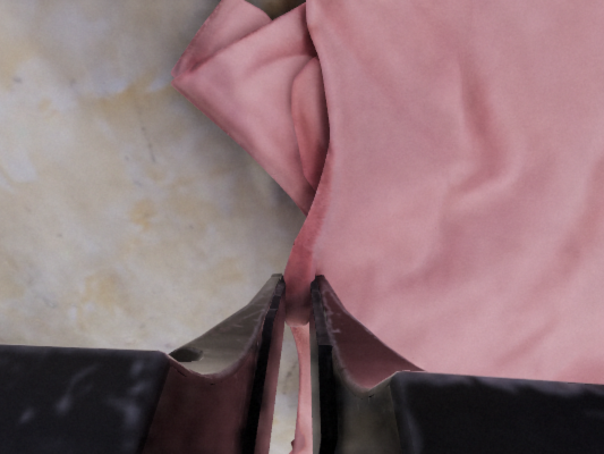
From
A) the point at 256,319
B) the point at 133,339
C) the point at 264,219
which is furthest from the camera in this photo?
the point at 133,339

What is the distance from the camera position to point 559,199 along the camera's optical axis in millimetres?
151

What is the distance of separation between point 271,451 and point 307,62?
228 millimetres

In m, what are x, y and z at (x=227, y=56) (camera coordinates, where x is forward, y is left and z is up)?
(0.130, 0.025, 0.057)

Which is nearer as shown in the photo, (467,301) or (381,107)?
(381,107)

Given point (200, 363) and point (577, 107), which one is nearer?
point (200, 363)

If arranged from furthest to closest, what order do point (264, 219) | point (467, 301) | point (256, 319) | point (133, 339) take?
point (133, 339), point (264, 219), point (467, 301), point (256, 319)

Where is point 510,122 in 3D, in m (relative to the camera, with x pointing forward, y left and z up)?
(0.139, -0.074, 0.037)

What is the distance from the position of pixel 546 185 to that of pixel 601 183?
0.025m

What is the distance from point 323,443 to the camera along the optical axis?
75mm

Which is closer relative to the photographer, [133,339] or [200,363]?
[200,363]

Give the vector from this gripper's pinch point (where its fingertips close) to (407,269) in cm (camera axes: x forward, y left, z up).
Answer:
(2.0, -4.5, -0.2)

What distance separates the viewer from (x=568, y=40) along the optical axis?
0.444ft

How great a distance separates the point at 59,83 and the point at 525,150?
0.606 feet

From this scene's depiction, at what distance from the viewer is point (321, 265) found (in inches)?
5.52

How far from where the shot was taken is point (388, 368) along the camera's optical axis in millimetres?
68

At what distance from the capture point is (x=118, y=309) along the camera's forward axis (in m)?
0.201

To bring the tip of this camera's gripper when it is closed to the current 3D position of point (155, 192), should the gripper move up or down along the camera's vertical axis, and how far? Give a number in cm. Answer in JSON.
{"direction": "up", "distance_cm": 3.1}

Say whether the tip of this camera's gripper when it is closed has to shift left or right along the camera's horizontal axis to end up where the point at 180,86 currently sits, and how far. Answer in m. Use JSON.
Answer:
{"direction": "left", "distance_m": 0.040}

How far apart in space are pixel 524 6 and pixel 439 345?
5.16 inches

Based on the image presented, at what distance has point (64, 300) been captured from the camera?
0.198 m

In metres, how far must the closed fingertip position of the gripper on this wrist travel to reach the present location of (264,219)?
0.052

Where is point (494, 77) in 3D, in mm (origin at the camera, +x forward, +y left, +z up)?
(135, -66, 51)

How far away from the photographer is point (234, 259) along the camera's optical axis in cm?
19.2

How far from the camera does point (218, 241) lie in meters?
0.188

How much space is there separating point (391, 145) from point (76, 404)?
0.123 m
